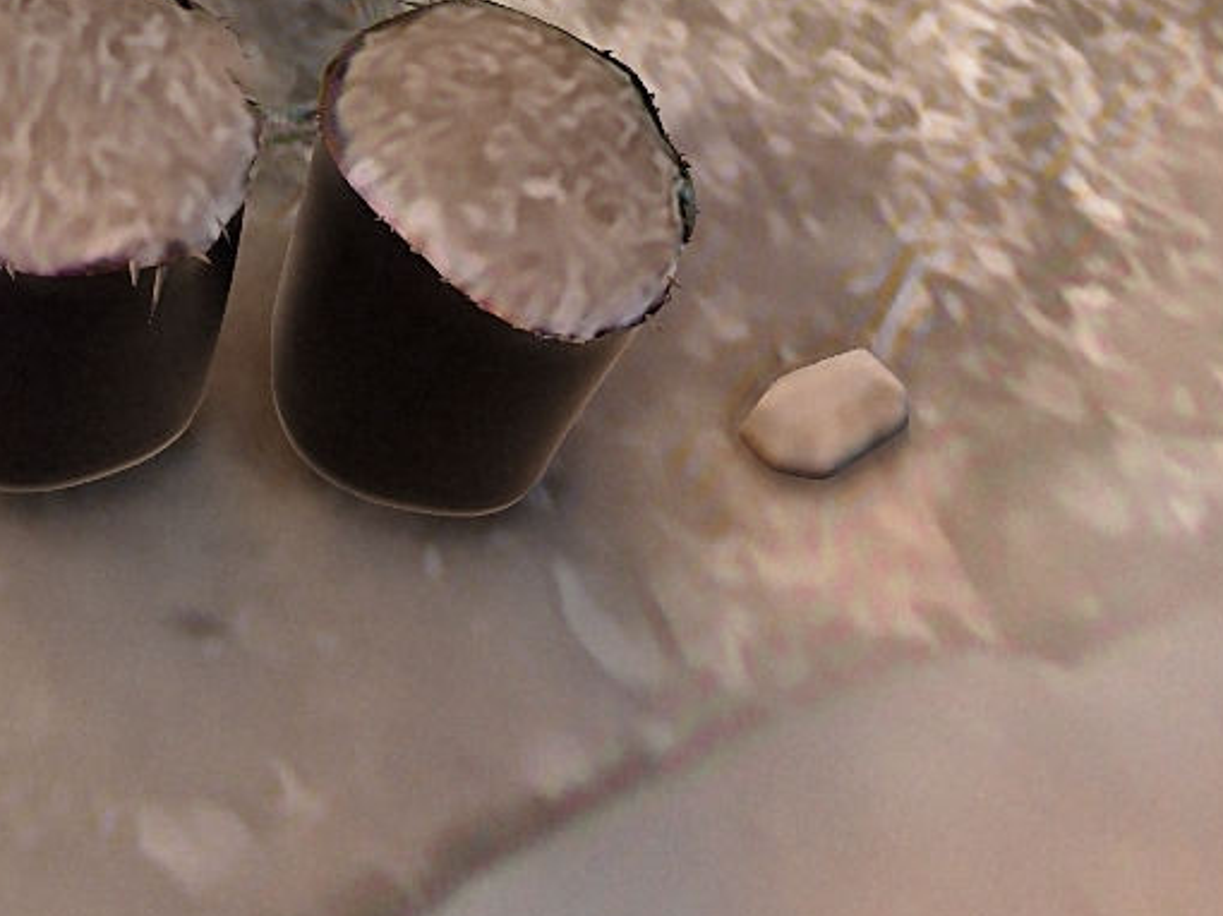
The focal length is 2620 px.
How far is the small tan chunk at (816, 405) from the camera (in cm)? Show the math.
Actual span ≈ 3.0 cm
Opposite edges: (794, 372), (854, 462)
Span in pixels = √((854 - 794)² + (462 - 372)²) = 108 px
Distance from the camera = focal length × actual span / span in pixels = 2620 × 3.0 / 108 = 72.8 cm
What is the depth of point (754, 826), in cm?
63.3
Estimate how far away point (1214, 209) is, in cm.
75.7
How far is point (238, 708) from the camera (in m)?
0.639
